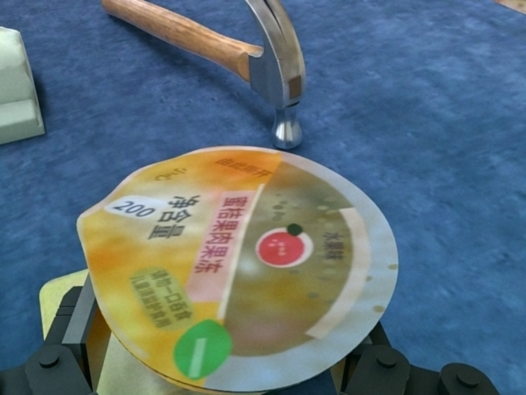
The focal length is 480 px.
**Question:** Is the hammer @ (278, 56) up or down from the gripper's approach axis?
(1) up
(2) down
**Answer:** (1)

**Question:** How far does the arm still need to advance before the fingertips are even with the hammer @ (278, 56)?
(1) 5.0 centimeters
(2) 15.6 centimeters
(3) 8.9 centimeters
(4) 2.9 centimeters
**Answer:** (2)

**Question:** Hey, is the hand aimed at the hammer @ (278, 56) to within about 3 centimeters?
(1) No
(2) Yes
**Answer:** (1)

